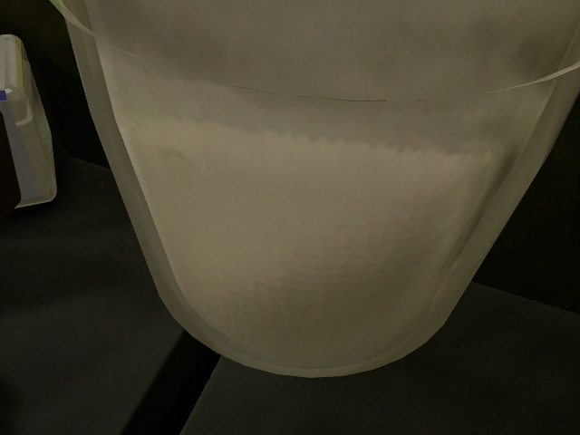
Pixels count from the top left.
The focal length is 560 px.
Depth of pixel <2, 94> from the viewer in inches? Round it.
Answer: 8
Depth of pixel <4, 207> from the viewer in inches? Round it.
Answer: 3
Depth of pixel <1, 89> from the viewer in inches? Round it.
Answer: 8
Depth of pixel <12, 188> from the viewer in inches? Round it.
Answer: 3
